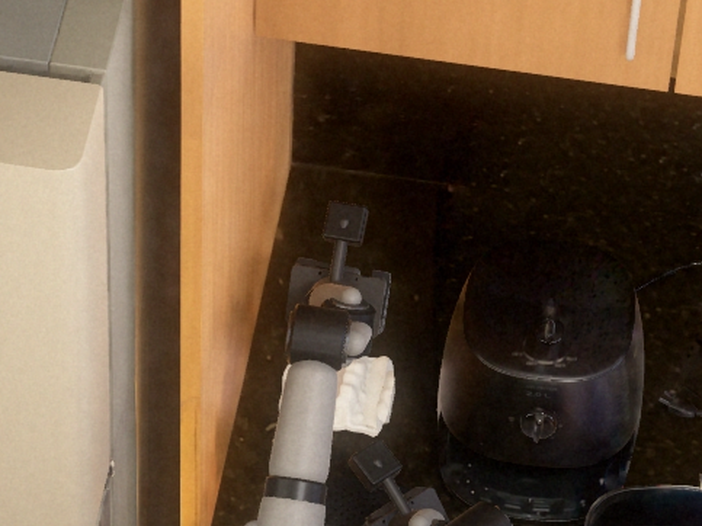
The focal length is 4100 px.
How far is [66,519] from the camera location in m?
4.106

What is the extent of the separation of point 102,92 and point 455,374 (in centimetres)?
77.2

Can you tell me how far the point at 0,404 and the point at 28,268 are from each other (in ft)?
0.708

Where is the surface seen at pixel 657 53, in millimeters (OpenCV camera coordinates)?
(312, -214, 4163)

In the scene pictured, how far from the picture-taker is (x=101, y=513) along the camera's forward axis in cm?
421.5

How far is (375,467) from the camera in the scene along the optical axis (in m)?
4.389

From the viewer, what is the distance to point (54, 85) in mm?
3777

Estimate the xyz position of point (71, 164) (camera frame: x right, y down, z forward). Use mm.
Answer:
(-253, -89, 3714)

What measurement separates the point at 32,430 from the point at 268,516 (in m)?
0.309

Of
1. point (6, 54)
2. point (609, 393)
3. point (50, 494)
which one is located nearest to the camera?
point (6, 54)

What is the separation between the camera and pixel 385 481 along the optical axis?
439.0cm

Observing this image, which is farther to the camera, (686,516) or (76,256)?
(686,516)

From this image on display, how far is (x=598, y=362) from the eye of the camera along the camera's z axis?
14.310ft

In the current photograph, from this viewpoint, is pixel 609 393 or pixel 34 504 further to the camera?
pixel 609 393

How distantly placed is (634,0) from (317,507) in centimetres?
61.5

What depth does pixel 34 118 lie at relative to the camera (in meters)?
3.749

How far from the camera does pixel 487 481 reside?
14.898 feet

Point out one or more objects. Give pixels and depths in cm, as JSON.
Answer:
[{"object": "black air fryer", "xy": [526, 324], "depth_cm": 438.8}]
